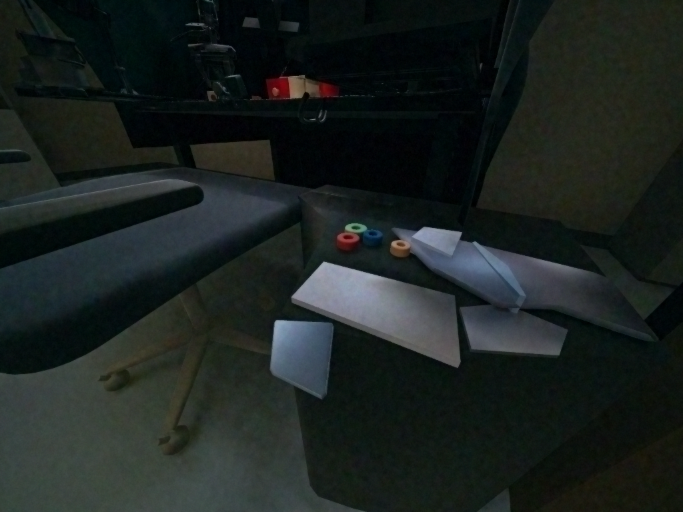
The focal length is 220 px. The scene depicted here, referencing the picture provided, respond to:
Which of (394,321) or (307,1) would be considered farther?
(307,1)

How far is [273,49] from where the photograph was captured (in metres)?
1.265

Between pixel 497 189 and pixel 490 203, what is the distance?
0.360ft

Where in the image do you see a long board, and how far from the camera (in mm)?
[403, 314], 215 mm

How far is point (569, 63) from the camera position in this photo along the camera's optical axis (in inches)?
49.38

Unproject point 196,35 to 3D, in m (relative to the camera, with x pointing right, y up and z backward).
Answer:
(-0.457, 0.697, -0.701)

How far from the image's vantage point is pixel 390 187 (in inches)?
51.61

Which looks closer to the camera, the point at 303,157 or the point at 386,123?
the point at 386,123

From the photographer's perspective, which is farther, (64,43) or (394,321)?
(64,43)

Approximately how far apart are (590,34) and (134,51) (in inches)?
85.72

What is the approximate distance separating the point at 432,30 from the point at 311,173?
1421 mm

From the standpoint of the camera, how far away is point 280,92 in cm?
88.6

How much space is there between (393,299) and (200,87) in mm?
1464

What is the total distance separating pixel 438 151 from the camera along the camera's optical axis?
0.531 metres

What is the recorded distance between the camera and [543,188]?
1545mm

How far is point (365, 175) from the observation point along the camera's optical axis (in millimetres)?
1351

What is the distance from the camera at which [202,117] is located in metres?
1.056

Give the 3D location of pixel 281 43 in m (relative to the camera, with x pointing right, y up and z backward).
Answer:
(-0.334, 1.177, -1.231)
